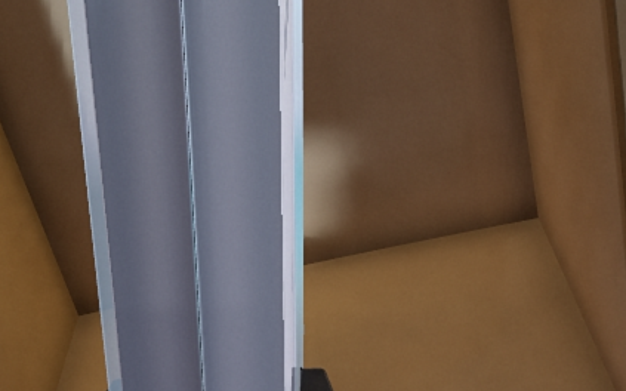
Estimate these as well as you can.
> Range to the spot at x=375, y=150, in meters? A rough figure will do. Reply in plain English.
I'd estimate 0.23 metres.
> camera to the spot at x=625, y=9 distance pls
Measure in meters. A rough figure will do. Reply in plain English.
Its depth is about 0.15 metres.
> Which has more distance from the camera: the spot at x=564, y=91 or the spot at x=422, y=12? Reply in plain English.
The spot at x=422, y=12.
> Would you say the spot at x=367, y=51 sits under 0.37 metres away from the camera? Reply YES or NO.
YES
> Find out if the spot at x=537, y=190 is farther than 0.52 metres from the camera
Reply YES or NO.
NO
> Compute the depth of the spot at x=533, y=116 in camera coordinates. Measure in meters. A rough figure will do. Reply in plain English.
I'd say 0.22 metres.
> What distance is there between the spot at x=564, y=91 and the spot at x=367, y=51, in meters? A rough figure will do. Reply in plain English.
About 0.05 metres apart.
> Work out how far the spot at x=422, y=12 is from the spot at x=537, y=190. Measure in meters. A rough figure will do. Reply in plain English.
Estimated: 0.04 metres.
